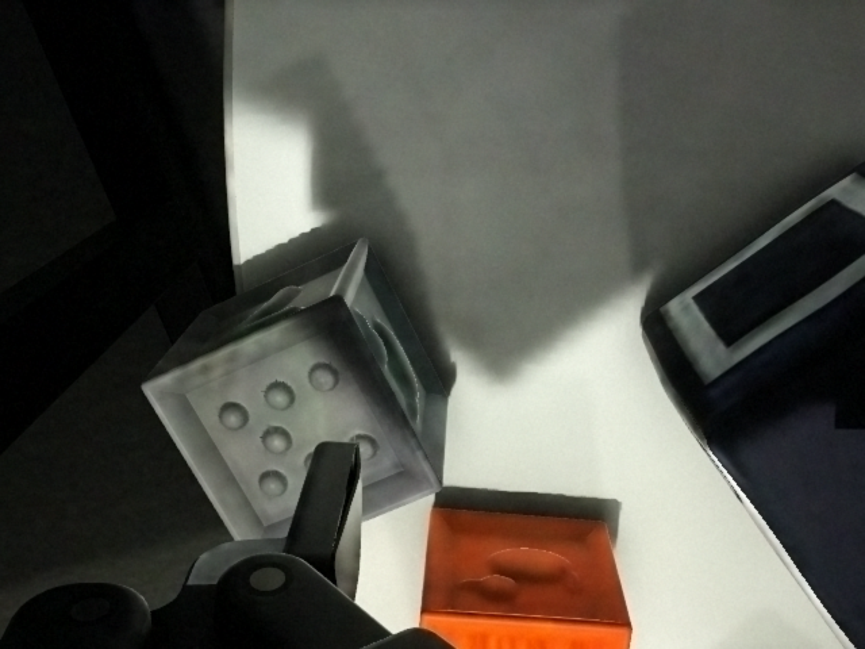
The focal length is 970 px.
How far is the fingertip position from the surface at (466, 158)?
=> Approximately 11.6 cm.
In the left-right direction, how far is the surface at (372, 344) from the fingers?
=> 4.6 cm left or so.
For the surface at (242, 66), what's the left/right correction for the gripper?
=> Should be 8.2 cm left.
